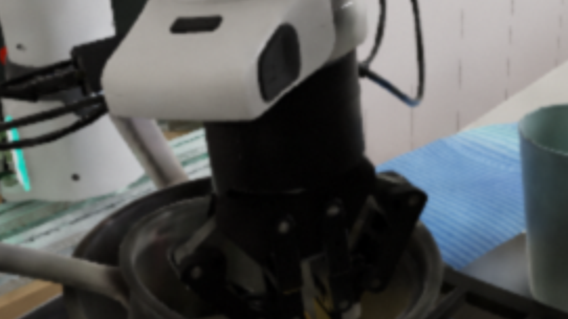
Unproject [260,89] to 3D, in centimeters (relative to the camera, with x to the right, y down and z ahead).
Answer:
(-0.9, -2.5, 28.9)

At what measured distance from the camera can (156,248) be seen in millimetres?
459

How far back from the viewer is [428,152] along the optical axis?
0.747 meters

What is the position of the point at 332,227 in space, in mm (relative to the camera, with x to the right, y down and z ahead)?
(23, 33, 394)

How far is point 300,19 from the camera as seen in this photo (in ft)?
1.016

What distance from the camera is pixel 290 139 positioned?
0.348m

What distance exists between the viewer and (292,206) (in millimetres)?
389

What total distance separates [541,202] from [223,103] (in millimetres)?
335

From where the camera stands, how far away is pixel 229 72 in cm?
28.0

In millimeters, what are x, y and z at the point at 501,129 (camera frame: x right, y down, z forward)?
(204, -29, 788)

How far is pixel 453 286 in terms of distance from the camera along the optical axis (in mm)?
566

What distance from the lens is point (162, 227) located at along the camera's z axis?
1.506 ft

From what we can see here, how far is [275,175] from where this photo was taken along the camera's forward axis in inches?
13.96
